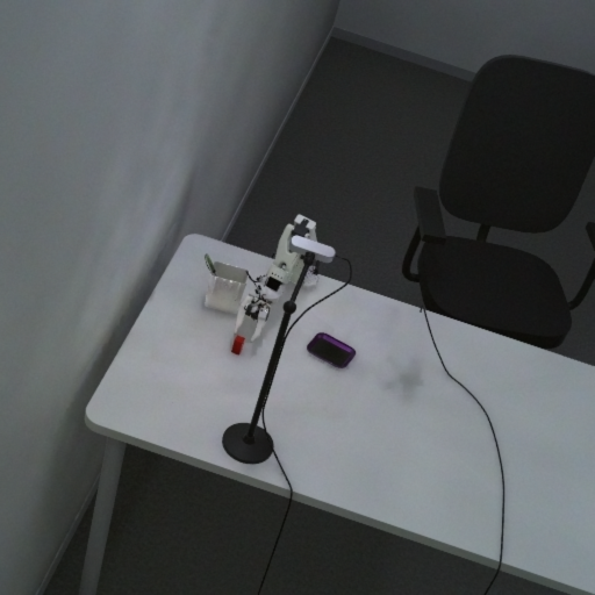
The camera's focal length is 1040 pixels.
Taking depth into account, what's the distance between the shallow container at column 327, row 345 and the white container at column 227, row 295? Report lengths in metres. Approximately 0.27 m.
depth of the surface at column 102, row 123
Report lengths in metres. I'd estimate 1.75 m.
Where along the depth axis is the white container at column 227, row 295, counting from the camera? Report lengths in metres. Its depth is about 2.49 m.
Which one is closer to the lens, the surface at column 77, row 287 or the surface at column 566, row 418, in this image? Looks like the surface at column 77, row 287.
